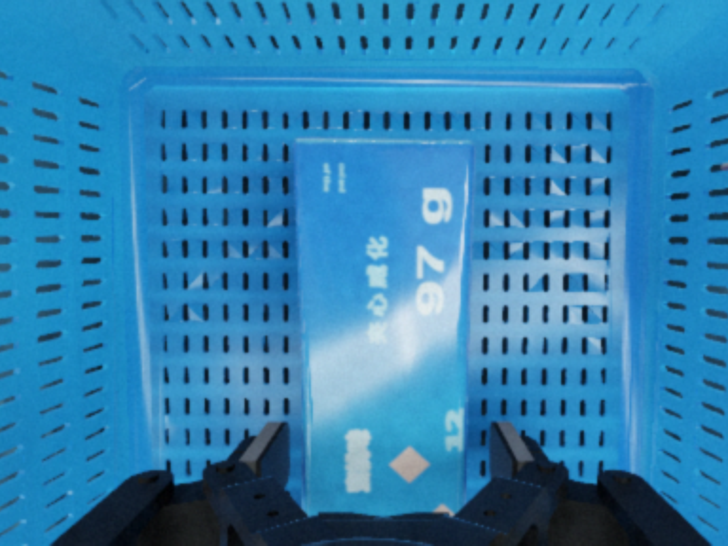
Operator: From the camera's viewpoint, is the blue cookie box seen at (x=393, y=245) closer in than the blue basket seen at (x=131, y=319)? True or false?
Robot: True
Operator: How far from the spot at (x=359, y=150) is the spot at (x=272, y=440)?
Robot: 9.4 cm
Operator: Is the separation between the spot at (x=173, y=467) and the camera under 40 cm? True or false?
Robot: True
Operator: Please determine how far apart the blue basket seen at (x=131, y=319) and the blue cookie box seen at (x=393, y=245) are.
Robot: 11.0 cm
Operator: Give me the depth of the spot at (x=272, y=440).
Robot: 17.2 cm
